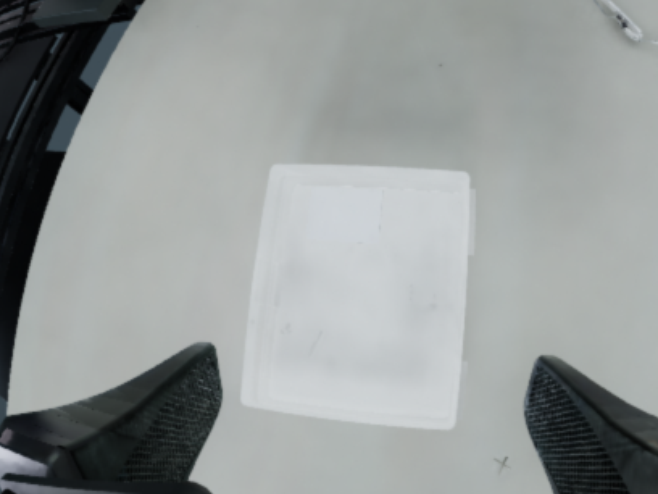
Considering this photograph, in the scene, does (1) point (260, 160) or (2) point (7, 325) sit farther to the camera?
(2) point (7, 325)

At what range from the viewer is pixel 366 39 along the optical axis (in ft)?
0.74

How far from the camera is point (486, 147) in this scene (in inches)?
7.71

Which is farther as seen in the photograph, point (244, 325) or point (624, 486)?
point (244, 325)

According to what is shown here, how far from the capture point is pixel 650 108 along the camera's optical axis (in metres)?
0.18

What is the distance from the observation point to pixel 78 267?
0.23m

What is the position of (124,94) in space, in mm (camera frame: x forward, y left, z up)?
(257, 147, 109)

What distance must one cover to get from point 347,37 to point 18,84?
13.33 inches

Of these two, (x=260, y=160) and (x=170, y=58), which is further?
(x=170, y=58)

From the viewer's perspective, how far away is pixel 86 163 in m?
0.25

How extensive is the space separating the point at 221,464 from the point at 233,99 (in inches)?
7.98

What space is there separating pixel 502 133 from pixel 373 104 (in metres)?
0.07

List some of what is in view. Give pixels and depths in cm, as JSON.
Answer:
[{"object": "white rectangular case", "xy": [394, 309], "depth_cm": 15.9}]

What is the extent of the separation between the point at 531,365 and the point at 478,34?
0.19 m

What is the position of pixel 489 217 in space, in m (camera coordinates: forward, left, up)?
(0.187, -0.077, 0.015)

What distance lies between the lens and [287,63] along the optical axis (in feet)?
0.76

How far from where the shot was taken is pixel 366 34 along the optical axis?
22.8 cm

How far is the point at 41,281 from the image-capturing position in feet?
0.77
